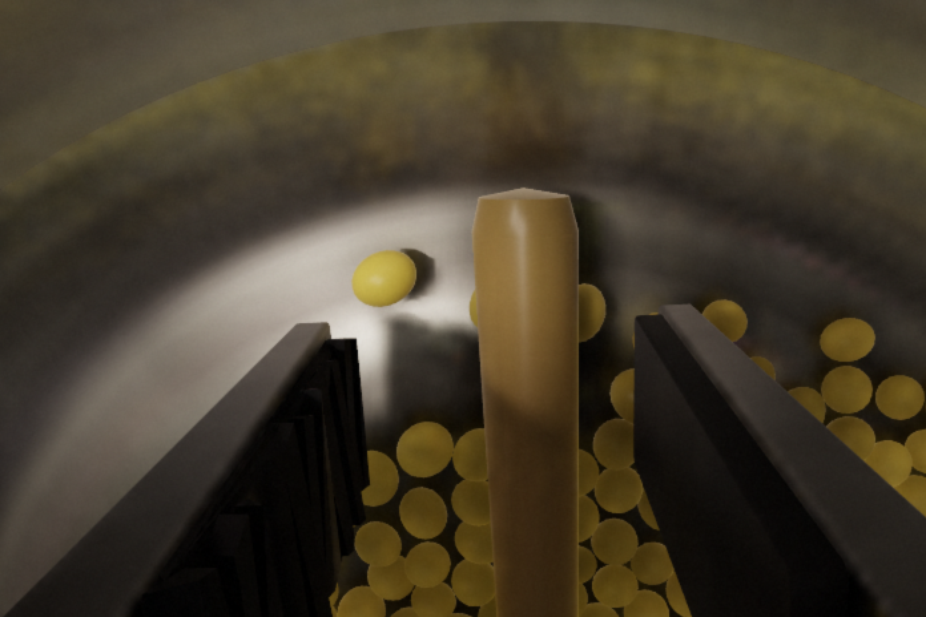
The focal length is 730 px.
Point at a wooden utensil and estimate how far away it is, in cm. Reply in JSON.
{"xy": [536, 424], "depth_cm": 8.4}
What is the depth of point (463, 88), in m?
0.086
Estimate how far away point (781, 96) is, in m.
0.085
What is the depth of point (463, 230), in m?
0.098
